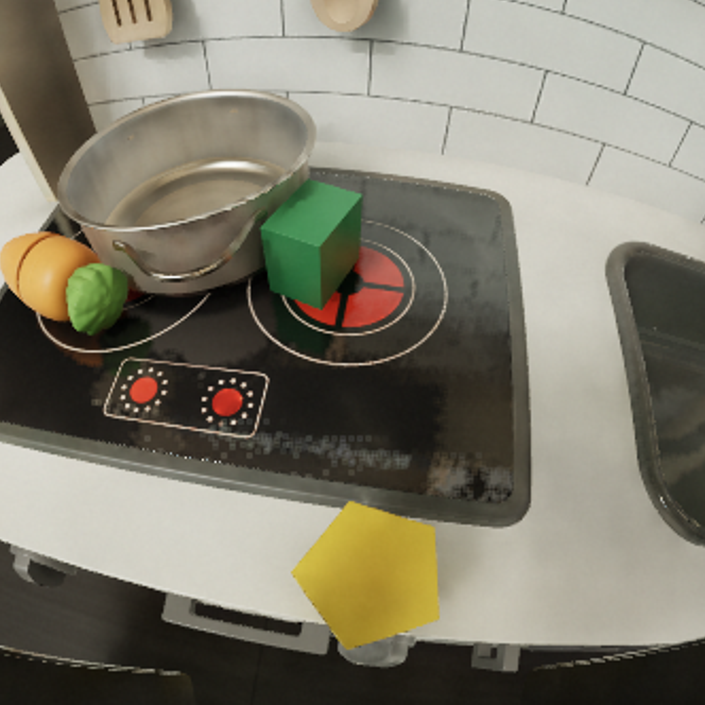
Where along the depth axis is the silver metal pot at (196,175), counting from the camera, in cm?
It's 26.4 cm away.
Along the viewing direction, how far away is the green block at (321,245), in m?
Close to 0.178 m.
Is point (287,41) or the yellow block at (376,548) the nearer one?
That would be the yellow block at (376,548).
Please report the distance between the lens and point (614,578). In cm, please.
14.8 cm from the camera.
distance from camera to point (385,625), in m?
0.106 m, roughly.
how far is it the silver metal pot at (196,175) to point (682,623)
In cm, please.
Estimated: 33.2 cm.
